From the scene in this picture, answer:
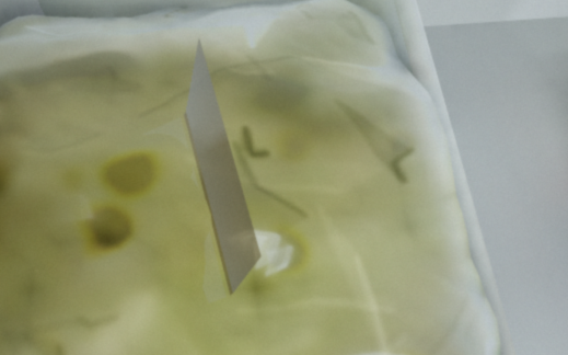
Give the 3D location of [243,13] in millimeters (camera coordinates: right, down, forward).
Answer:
(-13, -53, 163)

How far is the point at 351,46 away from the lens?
0.510ft

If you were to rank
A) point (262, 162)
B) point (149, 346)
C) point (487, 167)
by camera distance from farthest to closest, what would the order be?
1. point (487, 167)
2. point (262, 162)
3. point (149, 346)

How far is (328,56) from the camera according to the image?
5.93 inches

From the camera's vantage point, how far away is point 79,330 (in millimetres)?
102

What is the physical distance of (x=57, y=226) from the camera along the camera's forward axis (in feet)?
0.383

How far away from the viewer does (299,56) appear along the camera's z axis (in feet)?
0.481

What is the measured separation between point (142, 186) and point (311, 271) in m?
0.044

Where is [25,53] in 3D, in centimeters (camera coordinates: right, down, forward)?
(-7.7, -3.7, 15.1)

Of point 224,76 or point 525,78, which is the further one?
point 525,78

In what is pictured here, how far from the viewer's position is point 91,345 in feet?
0.330

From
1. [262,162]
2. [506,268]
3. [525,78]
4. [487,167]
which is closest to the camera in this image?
[262,162]

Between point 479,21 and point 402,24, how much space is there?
0.539 ft

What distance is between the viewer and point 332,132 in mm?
127

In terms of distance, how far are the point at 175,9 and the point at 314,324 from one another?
14.7 centimetres

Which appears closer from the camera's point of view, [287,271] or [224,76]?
[287,271]

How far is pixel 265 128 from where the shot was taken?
0.128 metres

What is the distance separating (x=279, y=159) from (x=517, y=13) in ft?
0.773

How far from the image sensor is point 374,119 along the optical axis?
13.2 cm

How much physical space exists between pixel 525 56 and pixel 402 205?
20.9 cm

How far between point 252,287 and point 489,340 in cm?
5.5

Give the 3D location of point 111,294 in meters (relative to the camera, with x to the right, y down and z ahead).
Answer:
(-0.037, 0.025, 0.105)

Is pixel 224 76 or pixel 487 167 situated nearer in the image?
pixel 224 76
